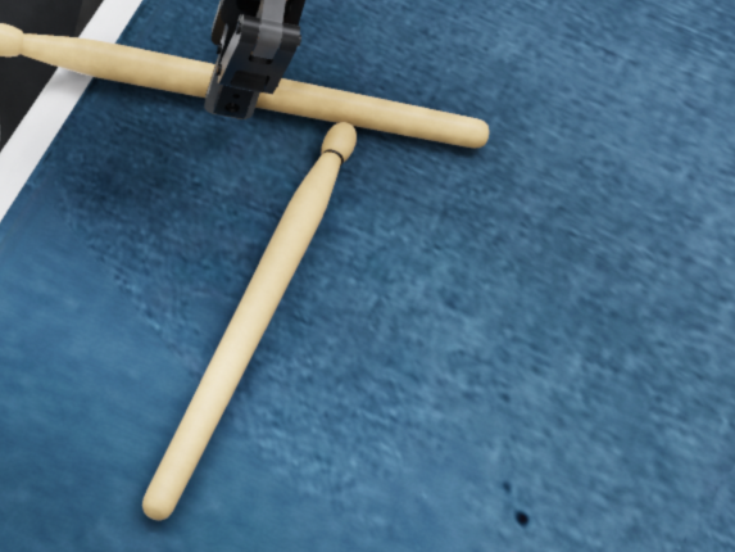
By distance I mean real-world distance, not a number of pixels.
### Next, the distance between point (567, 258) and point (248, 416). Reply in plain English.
Around 0.18 meters.

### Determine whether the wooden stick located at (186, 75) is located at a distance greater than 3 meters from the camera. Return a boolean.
False

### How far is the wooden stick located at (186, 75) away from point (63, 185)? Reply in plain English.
Somewhere around 0.08 meters.

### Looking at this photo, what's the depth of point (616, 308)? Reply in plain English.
1.33 meters.

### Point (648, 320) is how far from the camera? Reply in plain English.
Around 1.33 meters.

